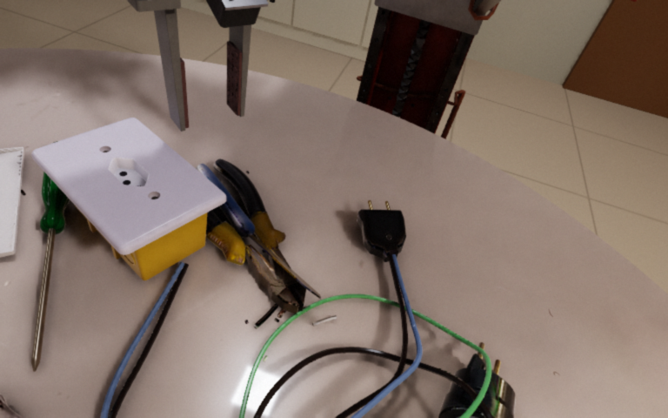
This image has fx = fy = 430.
Tell me how far into the scene the black plug at x=385, y=229 sits, measured from the camera.
It's roughly 357 mm from the lens.

Report the longest visible dimension of the white wall socket.
Roughly 120 mm at its longest.

Width of the white wall socket please.
83 mm

Work out how far the white wall socket is from the camera's viewpoint.
I'd say 315 mm.

